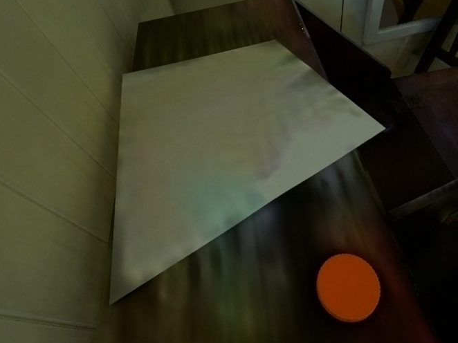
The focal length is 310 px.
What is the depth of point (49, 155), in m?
0.280
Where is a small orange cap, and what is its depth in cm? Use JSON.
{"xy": [351, 286], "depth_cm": 24.6}
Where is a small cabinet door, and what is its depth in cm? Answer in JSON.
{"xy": [408, 221], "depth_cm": 34.3}
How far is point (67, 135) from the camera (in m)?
0.314
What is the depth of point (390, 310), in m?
0.246
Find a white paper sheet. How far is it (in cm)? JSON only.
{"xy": [192, 116], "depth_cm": 39.2}
